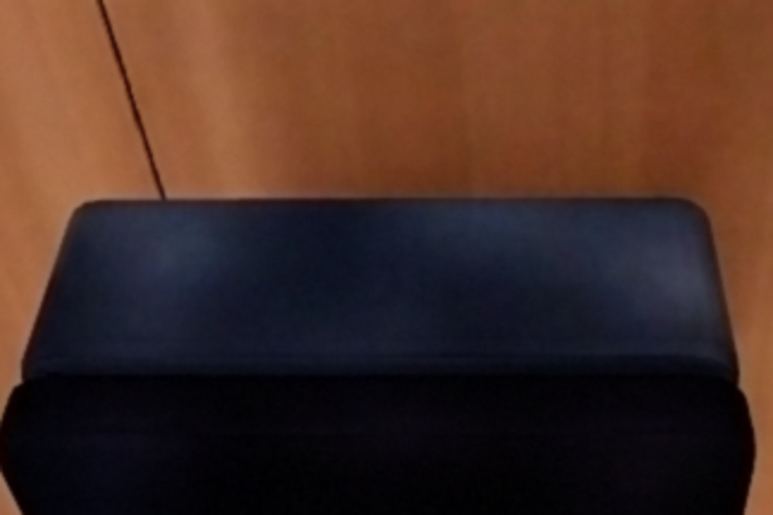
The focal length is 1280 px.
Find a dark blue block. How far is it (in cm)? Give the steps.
Position in the image: (328, 468)
Endpoints: (4, 480), (751, 480)
Size in pixels = 751 - 4 = 747 px
Physical size ~ 5.7 cm
Depth = focal length * physical size / size in pixels = 1280 * 5.7 / 747 = 9.8 cm
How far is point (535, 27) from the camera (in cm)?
15.3
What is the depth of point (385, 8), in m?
0.152
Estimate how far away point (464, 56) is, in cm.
15.6
